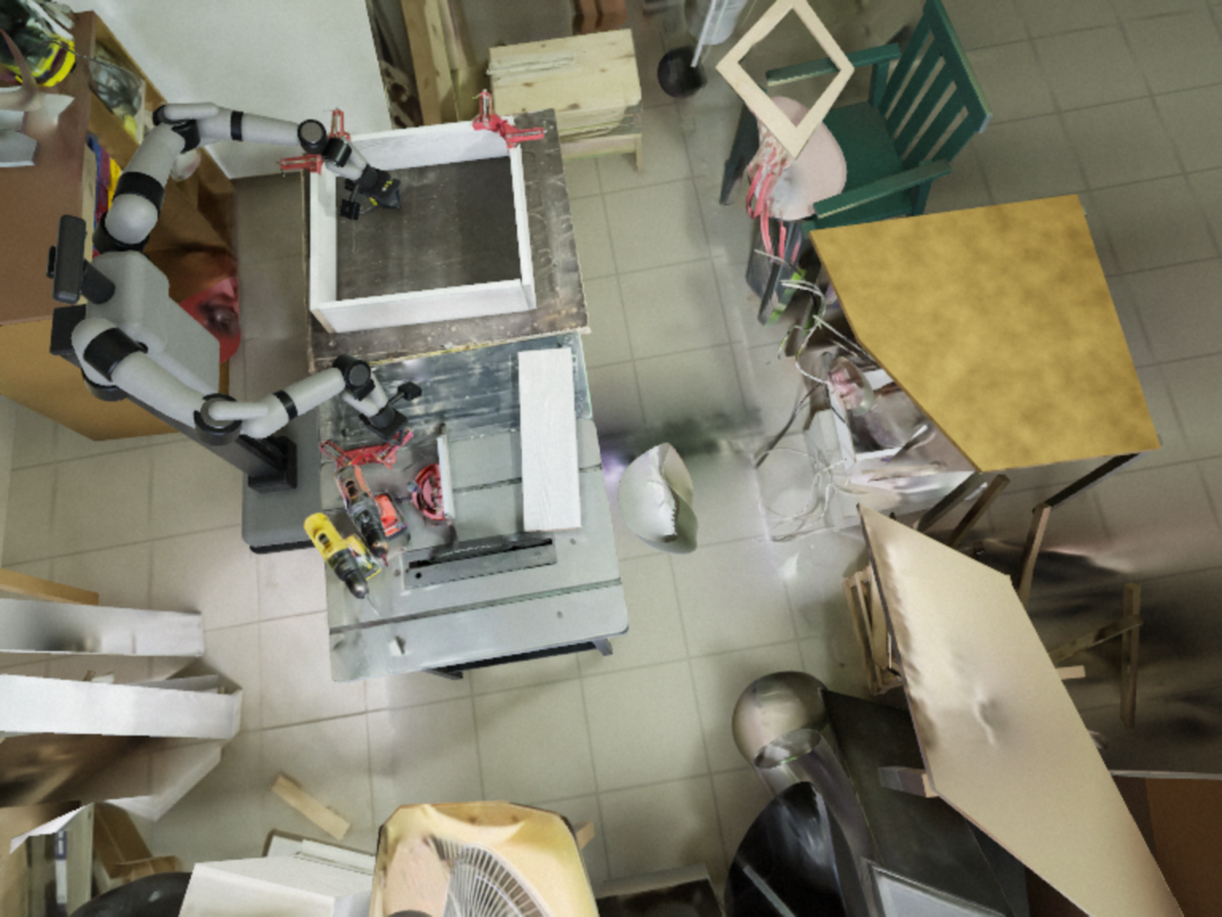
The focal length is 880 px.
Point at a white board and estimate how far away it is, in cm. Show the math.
Location: (554, 503)
Opposite edges: (543, 350), (553, 531)
Size in the image = √((553 - 543)² + (531 - 350)²) = 181 px
True size ≈ 45.5 cm
Depth = focal length · true size / size in the image = 880 · 45.5 / 181 = 221.2 cm
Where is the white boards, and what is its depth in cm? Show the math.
Location: (105, 706)
Opposite edges: (114, 733), (117, 684)
Size in the image = √((117 - 114)² + (733 - 684)²) = 49 px
True size ≈ 12.8 cm
Depth = focal length · true size / size in the image = 880 · 12.8 / 49 = 229.9 cm
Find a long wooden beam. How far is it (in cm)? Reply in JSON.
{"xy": [436, 67], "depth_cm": 323.6}
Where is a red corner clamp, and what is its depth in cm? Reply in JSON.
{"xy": [484, 121], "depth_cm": 224.4}
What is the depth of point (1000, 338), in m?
2.243
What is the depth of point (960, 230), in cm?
234.3
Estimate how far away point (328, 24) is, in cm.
297.4
